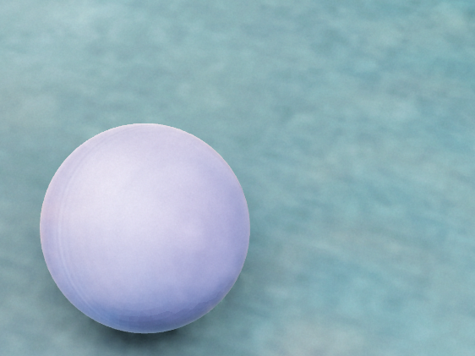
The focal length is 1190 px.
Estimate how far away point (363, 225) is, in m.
0.399
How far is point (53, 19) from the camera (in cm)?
49.4
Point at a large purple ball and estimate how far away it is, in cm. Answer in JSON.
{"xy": [170, 216], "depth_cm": 33.1}
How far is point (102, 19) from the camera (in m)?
0.492
